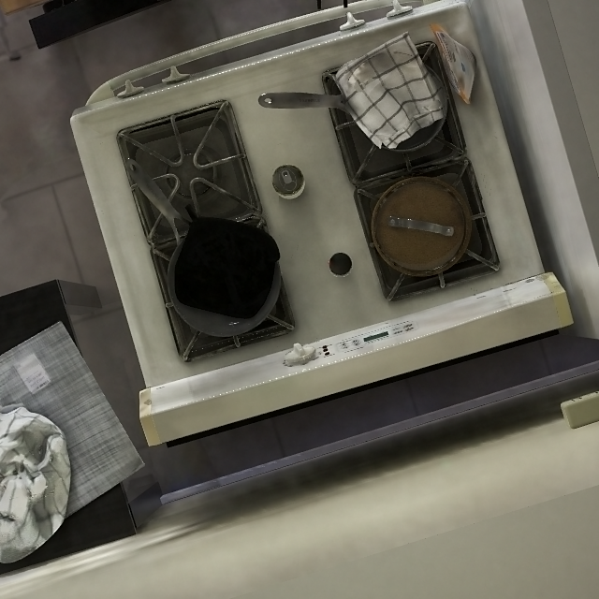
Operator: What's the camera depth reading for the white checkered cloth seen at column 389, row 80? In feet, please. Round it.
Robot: 14
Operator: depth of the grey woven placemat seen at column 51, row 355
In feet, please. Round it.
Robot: 15
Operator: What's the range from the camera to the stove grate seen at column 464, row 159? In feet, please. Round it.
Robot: 15
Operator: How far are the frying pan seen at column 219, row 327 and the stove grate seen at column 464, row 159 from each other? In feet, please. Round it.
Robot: 2
